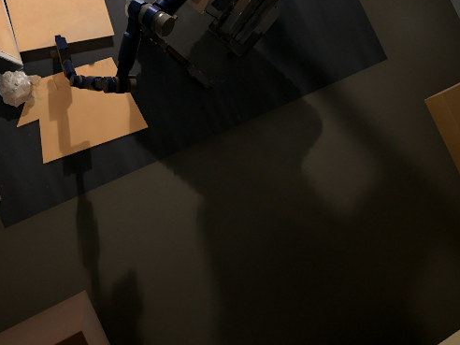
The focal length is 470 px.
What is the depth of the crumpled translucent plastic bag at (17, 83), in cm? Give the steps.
Real size ≈ 16.6 cm
Edge pixels: (11, 105), (22, 70)
Size in pixels = √((22 - 11)² + (105 - 70)²) = 37 px
Distance = focal length · real size / size in pixels = 470 · 16.6 / 37 = 210.9 cm
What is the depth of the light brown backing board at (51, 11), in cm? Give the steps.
Real size ≈ 44.4 cm
Edge pixels: (10, 19), (104, 2)
Size in pixels = √((104 - 10)² + (19 - 2)²) = 96 px
Distance = focal length · real size / size in pixels = 470 · 44.4 / 96 = 217.4 cm
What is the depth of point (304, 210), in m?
2.403
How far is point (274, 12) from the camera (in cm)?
212.1
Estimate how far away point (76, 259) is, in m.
2.104
